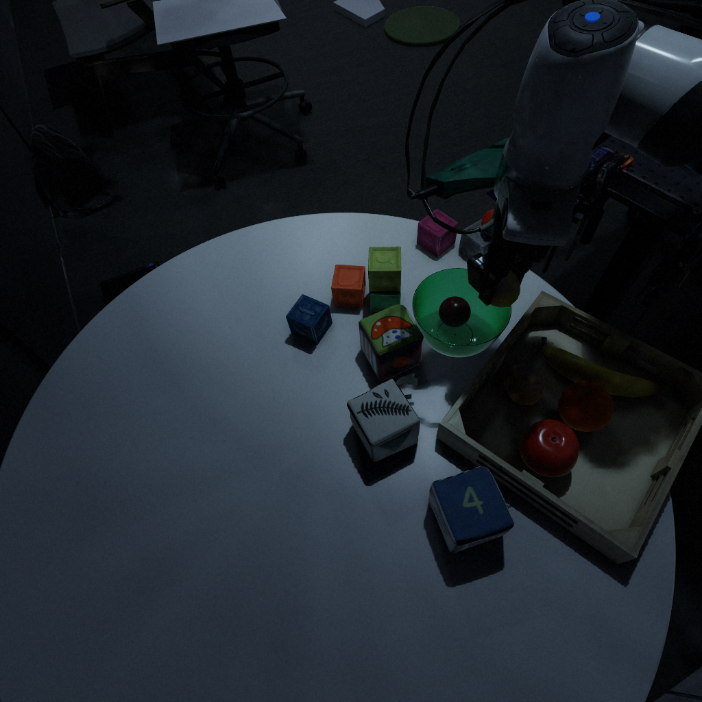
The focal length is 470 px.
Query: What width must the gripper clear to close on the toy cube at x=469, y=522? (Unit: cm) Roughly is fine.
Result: 9
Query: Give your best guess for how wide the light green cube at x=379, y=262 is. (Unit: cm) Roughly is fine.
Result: 5
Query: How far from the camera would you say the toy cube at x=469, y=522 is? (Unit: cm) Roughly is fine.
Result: 57
